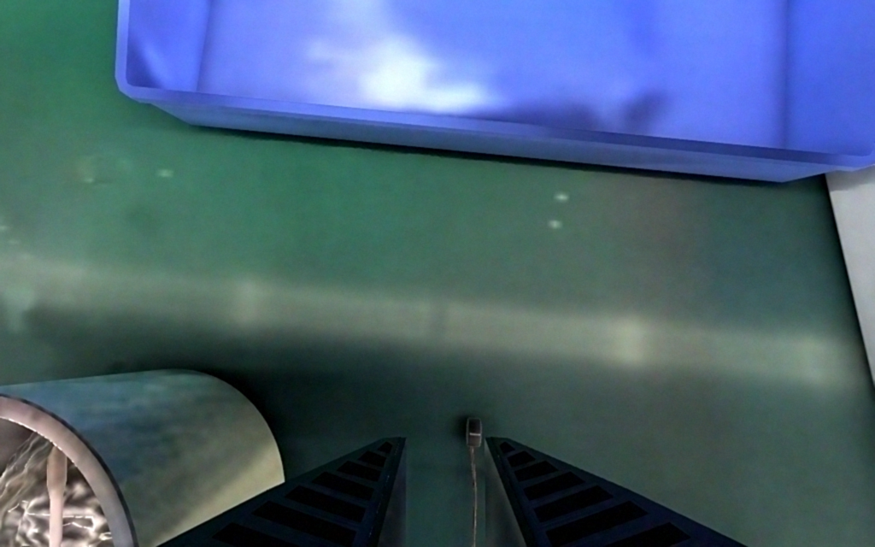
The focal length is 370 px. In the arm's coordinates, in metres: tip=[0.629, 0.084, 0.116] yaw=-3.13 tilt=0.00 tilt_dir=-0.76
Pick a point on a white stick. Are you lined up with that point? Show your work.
White stick: pixel (57, 488)
Going straight down, the gripper lands at: (441, 410)
Offset right in the picture ≈ -0.094 m
Offset up in the picture ≈ -0.006 m
Picture right, in the arm's axes = (cos(yaw), sin(yaw)) = (cos(-3.13), sin(-3.13)) = (-1.000, -0.012)
Picture up, in the arm's axes = (-sin(yaw), cos(yaw)) = (0.012, -1.000)
Move = offset right × picture right + offset up × picture up = -0.094 × (-1.000, -0.012) + (-0.006) × (0.012, -1.000) = (0.094, 0.007) m
New position = tip + move = (0.629, 0.084) + (0.094, 0.007) = (0.723, 0.091) m
Distance to move = √(0.094² + 0.007²) = 0.094 m
Lined up (within 0.02 m)? 0.094 ≥ 0.02, so no
